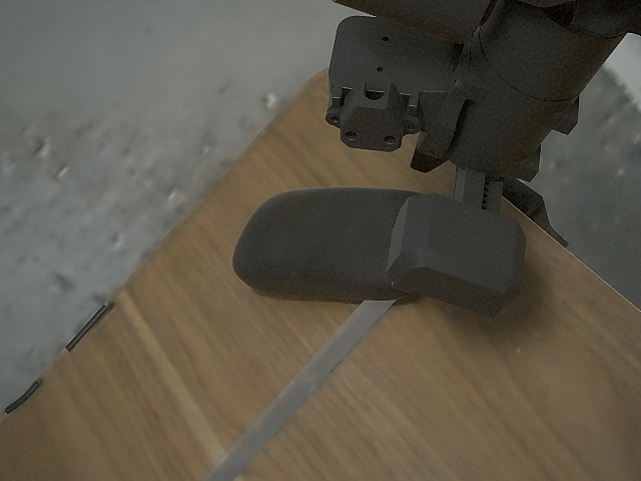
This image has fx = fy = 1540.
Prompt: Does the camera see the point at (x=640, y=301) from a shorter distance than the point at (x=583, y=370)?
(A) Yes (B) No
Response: B

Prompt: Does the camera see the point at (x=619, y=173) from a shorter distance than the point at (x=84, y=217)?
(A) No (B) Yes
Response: A

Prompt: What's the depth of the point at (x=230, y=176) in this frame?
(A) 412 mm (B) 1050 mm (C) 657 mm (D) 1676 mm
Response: B

